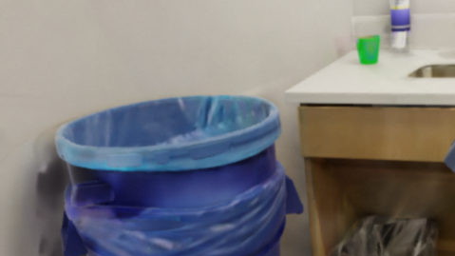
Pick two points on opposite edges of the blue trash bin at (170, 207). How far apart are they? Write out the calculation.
Physical size ≈ 60.1 cm
Edges: (64, 203), (301, 203)
Size in the image = 301 - 64 = 237 px
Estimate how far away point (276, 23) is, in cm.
221.5
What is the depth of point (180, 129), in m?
2.03
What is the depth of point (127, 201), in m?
1.57
